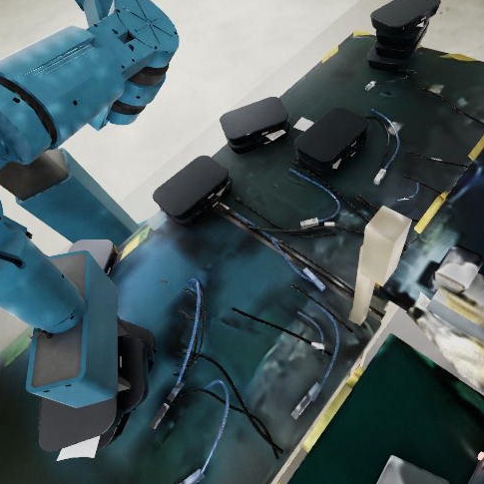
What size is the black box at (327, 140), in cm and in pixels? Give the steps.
Actual size ≈ 16.3 cm
Opposite edges: (306, 158), (358, 114)
Apparent size = sqrt((358 - 306)^2 + (158 - 114)^2) = 68 px
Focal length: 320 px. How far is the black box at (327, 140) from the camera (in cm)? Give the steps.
Distance from the camera = focal length * actual size / apparent size = 320 * 16.3 / 68 = 76.7 cm
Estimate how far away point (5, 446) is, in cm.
54.4
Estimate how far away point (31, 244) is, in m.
0.235
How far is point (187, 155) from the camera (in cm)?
201.2
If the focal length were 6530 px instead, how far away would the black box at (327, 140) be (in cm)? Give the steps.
Distance from the camera = focal length * actual size / apparent size = 6530 * 16.3 / 68 = 1565.3 cm
